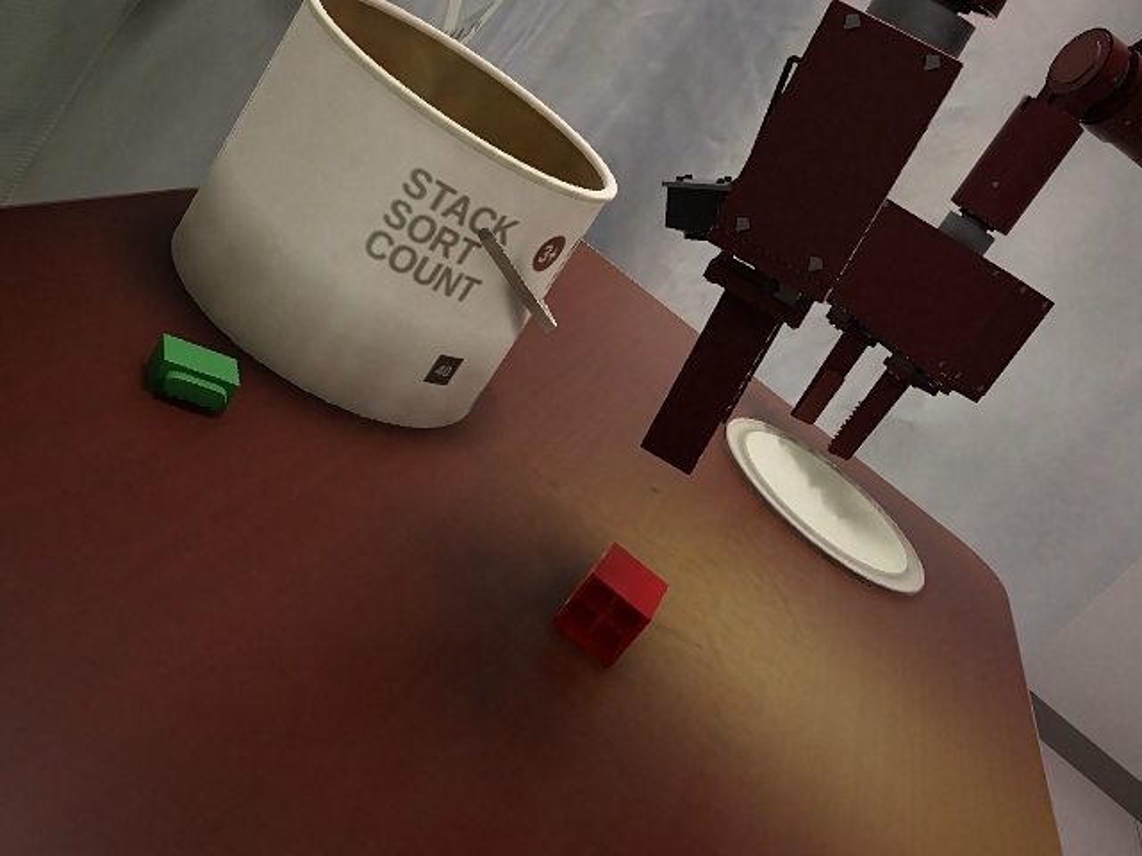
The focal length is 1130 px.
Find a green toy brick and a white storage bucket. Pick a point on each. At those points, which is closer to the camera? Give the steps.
Green toy brick: pixel (195, 382), depth ≈ 44.5 cm
White storage bucket: pixel (395, 304), depth ≈ 49.8 cm
Depths: 44.5 < 49.8
Closer to the camera: green toy brick
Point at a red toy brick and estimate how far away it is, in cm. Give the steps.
Location: (602, 594)
Edges: (580, 645), (645, 565)
Size in pixels = √((645 − 580)² + (645 − 565)²) = 103 px
Physical size ≈ 4.8 cm
Distance from the camera = focal length × physical size / size in pixels = 1130 × 4.8 / 103 = 52.7 cm
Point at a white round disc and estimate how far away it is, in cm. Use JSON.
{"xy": [848, 535], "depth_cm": 78.9}
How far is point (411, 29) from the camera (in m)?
0.592
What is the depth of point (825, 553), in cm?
74.2
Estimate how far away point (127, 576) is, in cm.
36.0
